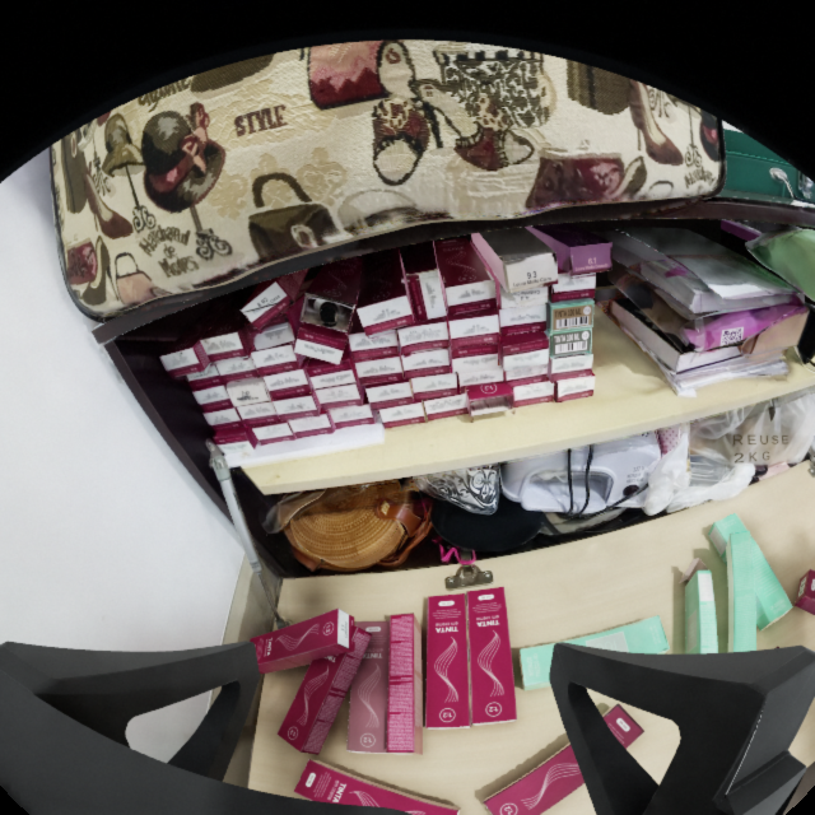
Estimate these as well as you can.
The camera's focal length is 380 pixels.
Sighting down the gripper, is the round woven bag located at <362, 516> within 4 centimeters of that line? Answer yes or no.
no
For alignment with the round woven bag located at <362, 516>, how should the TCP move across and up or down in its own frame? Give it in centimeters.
6.2 centimeters left / 4.1 centimeters down
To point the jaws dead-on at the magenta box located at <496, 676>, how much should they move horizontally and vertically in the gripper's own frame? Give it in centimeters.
9.8 centimeters right / 19.9 centimeters down
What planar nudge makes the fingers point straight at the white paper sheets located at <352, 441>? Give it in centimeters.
6.0 centimeters left / 6.5 centimeters up
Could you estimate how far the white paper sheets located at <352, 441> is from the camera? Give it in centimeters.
41.7 centimeters
